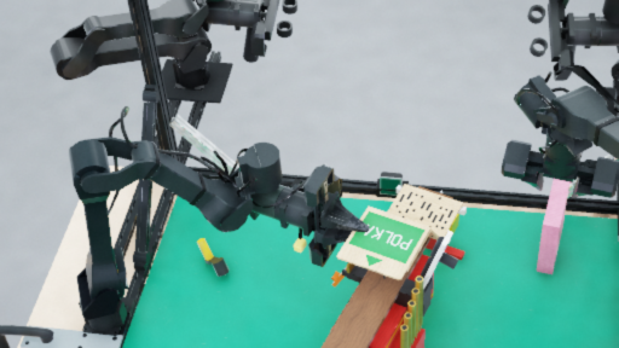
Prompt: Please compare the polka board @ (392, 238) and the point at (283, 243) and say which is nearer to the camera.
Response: The polka board @ (392, 238).

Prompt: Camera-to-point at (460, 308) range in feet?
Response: 6.3 feet.

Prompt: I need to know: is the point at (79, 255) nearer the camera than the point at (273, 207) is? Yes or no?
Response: No.

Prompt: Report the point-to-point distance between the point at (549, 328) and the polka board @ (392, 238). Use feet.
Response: 1.2 feet.

